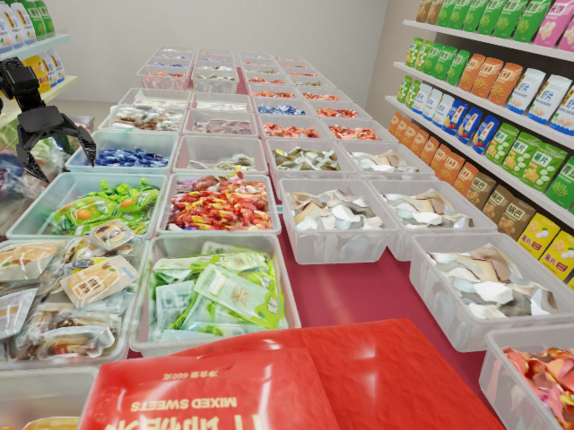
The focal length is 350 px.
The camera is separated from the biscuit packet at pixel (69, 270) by 64.6 centimeters.
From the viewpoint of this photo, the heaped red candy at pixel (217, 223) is 85.9 centimeters away.
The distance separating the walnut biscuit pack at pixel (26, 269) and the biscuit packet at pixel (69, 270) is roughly 6.5 centimeters.
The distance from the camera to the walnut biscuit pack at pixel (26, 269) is 61.7 centimeters.
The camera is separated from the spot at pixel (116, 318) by 57.5 centimeters.
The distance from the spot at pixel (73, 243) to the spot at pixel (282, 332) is 46.7 centimeters.
